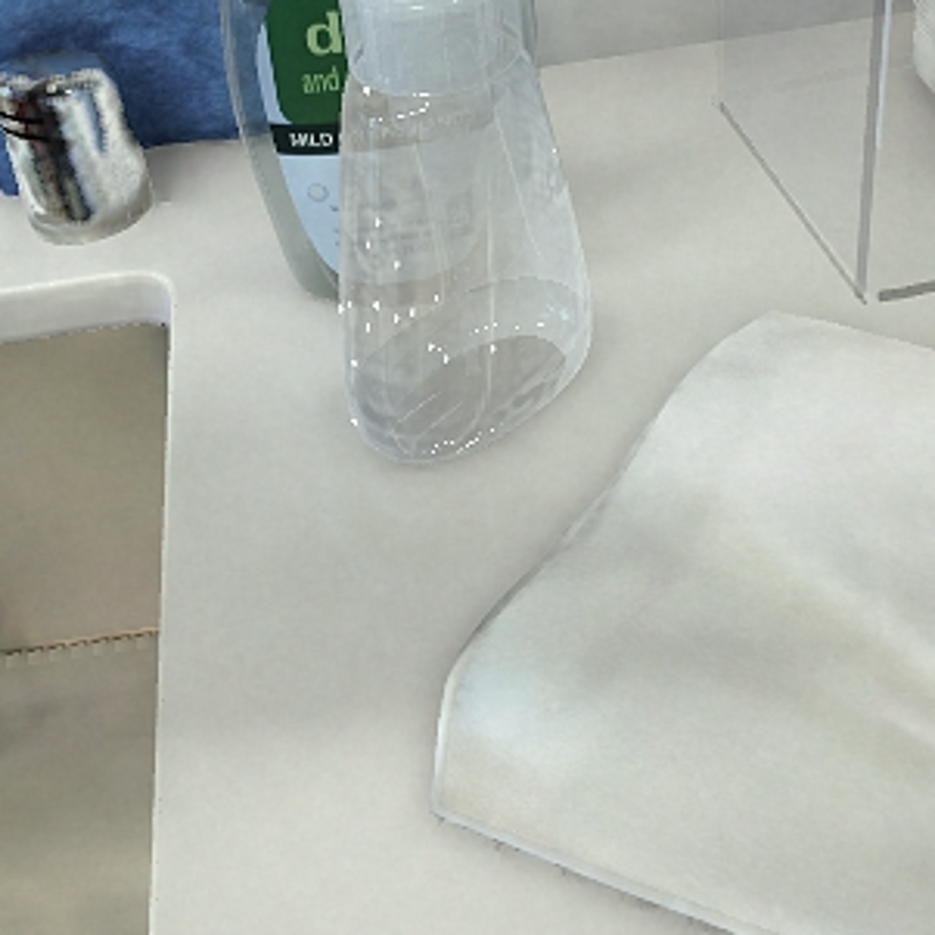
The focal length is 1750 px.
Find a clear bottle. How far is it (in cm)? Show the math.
Location: (448, 278)
Endpoints: (338, 277), (580, 242)
Span in pixels = sqrt((580 - 338)^2 + (277 - 242)^2) = 245 px
True span ≈ 6.5 cm
Distance from the camera = focal length * true span / span in pixels = 1750 * 6.5 / 245 = 46.4 cm
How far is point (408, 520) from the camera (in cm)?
44.5
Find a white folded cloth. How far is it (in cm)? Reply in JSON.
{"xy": [840, 597], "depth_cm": 39.8}
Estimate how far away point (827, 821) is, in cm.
35.2
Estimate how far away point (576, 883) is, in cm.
35.4
